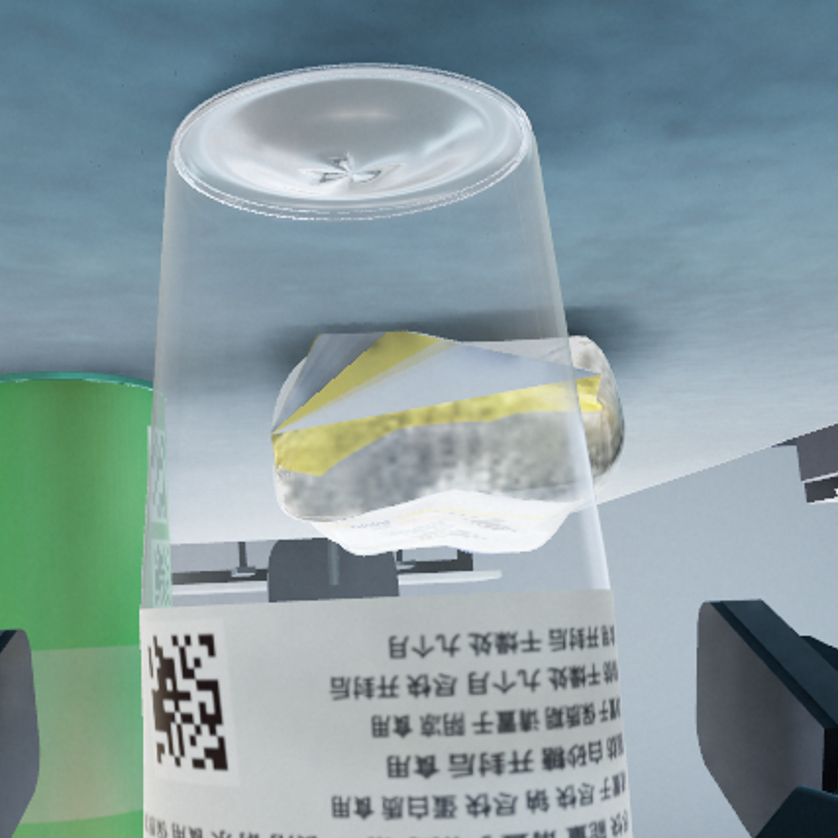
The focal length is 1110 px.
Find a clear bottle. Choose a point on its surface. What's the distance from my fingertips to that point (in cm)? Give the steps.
Where the fingertips would meet: at (364, 666), depth ≈ 14.9 cm
Clear bottle: at (354, 299), depth ≈ 13.4 cm
Ahead = object depth − fingertip depth = 13.4 − 14.9 = -1.5 cm
Right of the fingertips ≈ -0.2 cm
Down from the fingertips ≈ -4.8 cm
Straight-line distance = √(ahead² + right² + down²) = √((-1.5)² + (-0.2)² + (-4.8)²) = 5.0 cm
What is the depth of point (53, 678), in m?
0.305
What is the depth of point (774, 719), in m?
0.117
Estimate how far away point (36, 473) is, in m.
0.315
